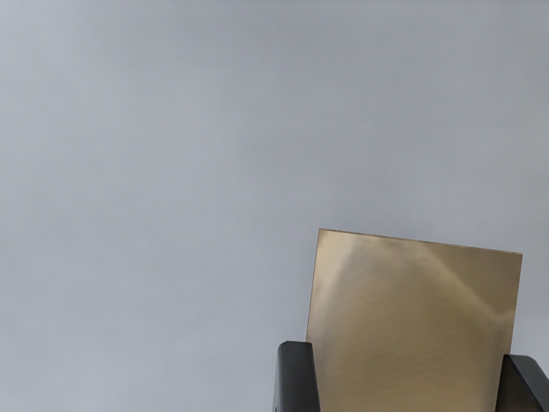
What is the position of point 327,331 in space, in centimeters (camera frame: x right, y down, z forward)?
(1.0, 2.4, 16.1)

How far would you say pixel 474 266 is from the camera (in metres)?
0.158

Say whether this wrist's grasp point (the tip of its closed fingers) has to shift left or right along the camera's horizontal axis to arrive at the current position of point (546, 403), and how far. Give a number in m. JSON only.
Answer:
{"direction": "right", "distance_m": 0.021}

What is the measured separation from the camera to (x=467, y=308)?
0.524 ft

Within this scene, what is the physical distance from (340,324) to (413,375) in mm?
18

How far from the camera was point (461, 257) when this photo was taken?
0.516ft

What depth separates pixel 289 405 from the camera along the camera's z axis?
0.136m

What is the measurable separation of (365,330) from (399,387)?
0.014 meters

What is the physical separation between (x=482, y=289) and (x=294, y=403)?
0.149 feet

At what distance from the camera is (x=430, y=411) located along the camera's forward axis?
165 millimetres

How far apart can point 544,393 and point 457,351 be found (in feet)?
0.067

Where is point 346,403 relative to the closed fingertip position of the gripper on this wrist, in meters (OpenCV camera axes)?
(-0.011, 0.002, -0.003)

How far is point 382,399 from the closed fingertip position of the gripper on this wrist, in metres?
0.005

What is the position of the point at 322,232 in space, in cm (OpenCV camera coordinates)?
(0.9, 0.5, 15.6)

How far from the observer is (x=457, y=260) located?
15.8cm

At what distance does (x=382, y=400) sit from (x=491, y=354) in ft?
0.074

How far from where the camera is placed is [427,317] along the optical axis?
0.160m

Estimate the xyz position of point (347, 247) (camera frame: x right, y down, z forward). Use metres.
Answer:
(0.013, 0.008, 0.157)

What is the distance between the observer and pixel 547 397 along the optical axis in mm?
144

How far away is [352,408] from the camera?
165 mm
